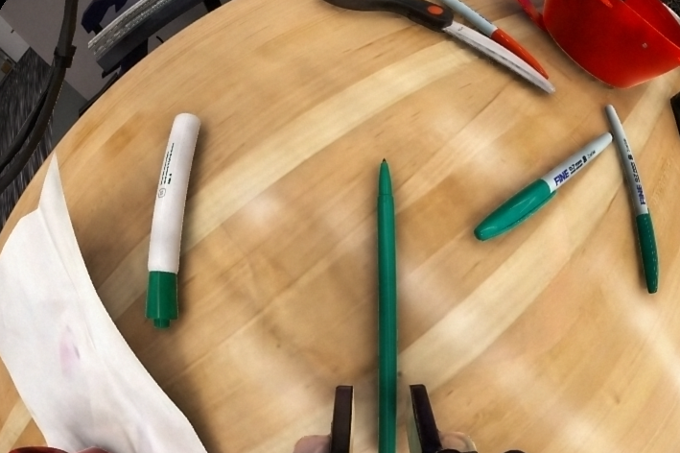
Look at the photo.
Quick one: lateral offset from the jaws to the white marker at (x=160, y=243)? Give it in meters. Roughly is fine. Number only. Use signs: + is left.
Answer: 0.11
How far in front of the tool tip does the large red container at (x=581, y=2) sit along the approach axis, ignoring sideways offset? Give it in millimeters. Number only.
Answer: 52
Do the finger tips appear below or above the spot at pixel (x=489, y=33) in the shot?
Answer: below
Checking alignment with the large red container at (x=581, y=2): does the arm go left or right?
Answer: right
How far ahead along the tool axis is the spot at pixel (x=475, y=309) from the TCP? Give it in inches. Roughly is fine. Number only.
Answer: 1
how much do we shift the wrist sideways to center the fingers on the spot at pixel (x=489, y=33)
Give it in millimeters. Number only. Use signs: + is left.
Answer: -85
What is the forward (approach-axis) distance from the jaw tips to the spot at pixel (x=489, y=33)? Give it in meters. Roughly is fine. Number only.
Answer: 0.10
